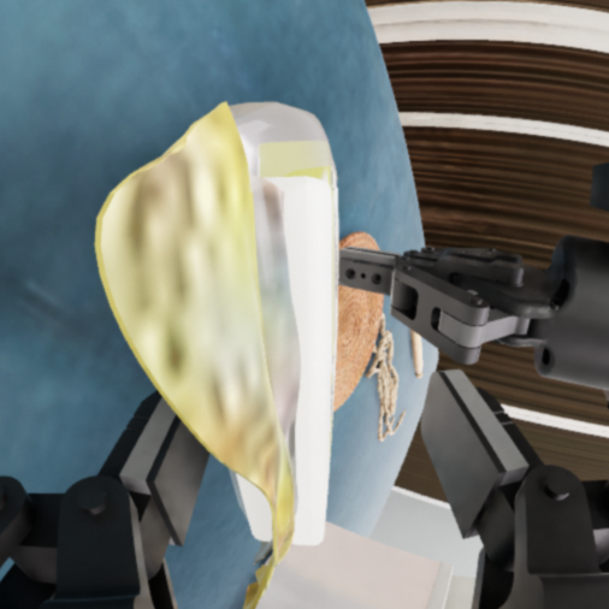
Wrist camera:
**Question:** Which one's nearer, the surface at (80, 321) or the beige twisted rope located at (389, 403)?
[1] the surface at (80, 321) [2] the beige twisted rope located at (389, 403)
**Answer:** 1

**Question:** So how far away from us is the surface at (152, 530) in this picture?
[1] 7.1 cm [2] 10.4 cm [3] 3.3 cm [4] 4.8 cm
**Answer:** 4

**Question:** Looking from the camera, how much further away is the surface at (315, 557) than the surface at (134, 361)?
[1] 14.6 cm [2] 21.3 cm [3] 31.0 cm [4] 10.1 cm
**Answer:** 1

**Question:** camera-to-surface at (430, 69) minus camera-to-surface at (319, 545)?
[1] 25.0 cm [2] 46.0 cm
**Answer:** 1

**Question:** How far from the camera would you say the surface at (460, 11) is?
[1] 34.4 cm [2] 67.3 cm [3] 9.0 cm [4] 17.6 cm
**Answer:** 1

**Question:** How long would a straight line from the surface at (315, 557) to the surface at (134, 361) be?
[1] 13.8 cm [2] 27.2 cm
**Answer:** 2

**Question:** Find the real distance, not the image one, between the beige twisted rope located at (389, 403) and the surface at (430, 69).
[1] 61.4 cm [2] 114.8 cm
**Answer:** 1

